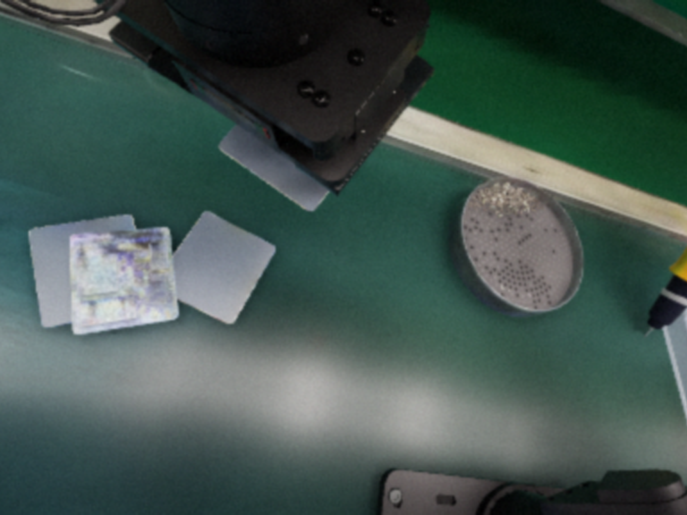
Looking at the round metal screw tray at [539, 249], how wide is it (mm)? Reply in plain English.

Measured across, the round metal screw tray at [539, 249] comes to 130mm.

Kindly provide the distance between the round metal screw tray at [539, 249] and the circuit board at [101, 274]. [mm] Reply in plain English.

Straight-line distance, the round metal screw tray at [539, 249] to the circuit board at [101, 274]: 351mm.

